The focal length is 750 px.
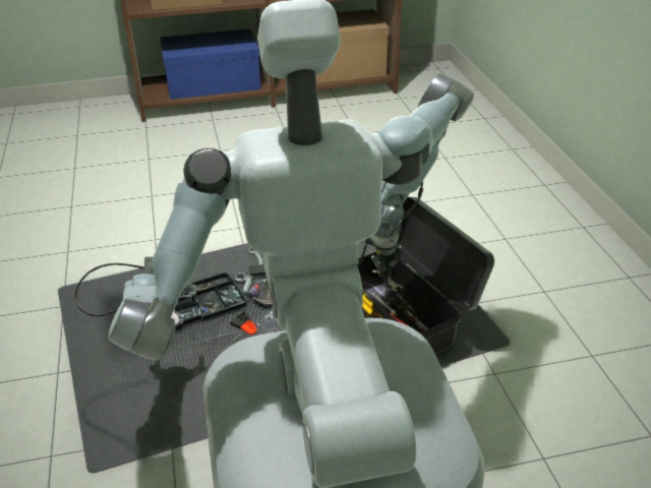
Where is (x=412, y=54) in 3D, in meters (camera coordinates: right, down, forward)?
(0.452, -0.986, 3.890)

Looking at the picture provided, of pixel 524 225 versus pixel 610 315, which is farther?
pixel 524 225

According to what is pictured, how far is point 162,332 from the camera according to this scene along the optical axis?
1423mm

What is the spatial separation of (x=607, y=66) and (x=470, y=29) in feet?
3.948

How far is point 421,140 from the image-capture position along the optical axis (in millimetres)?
1611

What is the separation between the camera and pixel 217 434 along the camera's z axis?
1635 millimetres

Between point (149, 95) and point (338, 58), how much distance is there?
89.3cm

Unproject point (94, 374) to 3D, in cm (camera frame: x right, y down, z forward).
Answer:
(-65.5, 37.0, 211.8)

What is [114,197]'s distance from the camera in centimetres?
289.1

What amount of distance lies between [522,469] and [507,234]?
1.017 metres

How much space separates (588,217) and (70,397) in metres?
1.869

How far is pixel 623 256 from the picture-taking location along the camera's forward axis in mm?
2537

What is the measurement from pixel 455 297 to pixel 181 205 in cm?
97.7

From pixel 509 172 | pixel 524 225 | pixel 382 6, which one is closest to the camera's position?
pixel 524 225

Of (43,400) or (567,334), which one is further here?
(567,334)

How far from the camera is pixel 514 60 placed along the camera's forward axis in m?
3.249

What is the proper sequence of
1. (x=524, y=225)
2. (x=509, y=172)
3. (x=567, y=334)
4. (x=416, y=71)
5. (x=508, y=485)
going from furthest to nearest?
(x=416, y=71) → (x=509, y=172) → (x=524, y=225) → (x=567, y=334) → (x=508, y=485)

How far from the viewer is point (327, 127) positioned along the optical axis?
5.276 ft

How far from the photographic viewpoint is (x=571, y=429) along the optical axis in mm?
1938

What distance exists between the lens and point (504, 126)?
3.330 meters

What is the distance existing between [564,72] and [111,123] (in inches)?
77.51

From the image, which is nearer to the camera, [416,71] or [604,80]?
[604,80]

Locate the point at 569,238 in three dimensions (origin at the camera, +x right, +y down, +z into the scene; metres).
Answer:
(0.856, -0.020, 2.628)
